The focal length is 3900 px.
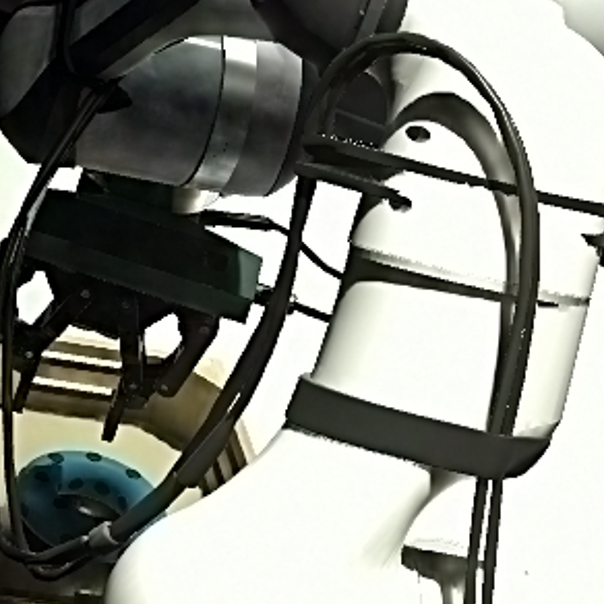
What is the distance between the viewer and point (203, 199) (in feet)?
7.453

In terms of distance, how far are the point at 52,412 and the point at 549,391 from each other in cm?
85.3

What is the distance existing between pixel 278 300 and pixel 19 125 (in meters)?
0.416

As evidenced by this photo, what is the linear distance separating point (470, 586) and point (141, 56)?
1.526ft

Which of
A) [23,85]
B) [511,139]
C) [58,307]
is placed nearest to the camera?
[511,139]

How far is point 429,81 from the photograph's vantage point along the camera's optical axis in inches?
67.15

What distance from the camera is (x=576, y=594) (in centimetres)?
175.8

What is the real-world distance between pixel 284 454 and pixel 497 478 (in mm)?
96

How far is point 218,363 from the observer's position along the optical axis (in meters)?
2.537

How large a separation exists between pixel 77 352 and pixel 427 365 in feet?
2.758

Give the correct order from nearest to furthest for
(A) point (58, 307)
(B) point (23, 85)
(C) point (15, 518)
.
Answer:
(C) point (15, 518)
(B) point (23, 85)
(A) point (58, 307)

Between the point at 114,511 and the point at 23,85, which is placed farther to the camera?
the point at 114,511

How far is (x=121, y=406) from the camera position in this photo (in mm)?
2361

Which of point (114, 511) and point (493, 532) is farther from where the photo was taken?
point (114, 511)

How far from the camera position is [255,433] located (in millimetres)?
2585

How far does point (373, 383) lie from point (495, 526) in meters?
0.081

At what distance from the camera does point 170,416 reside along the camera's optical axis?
253.6cm

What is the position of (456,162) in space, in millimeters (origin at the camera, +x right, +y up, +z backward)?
(67, 60, -1683)

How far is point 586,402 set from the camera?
277.0 centimetres

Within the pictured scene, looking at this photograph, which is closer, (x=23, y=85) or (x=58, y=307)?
(x=23, y=85)

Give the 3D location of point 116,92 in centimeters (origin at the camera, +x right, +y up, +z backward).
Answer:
(-9.9, 11.2, -208.5)

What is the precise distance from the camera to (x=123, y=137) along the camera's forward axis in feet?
6.964

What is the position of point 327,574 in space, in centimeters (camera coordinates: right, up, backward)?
(1.1, -11.7, -168.4)
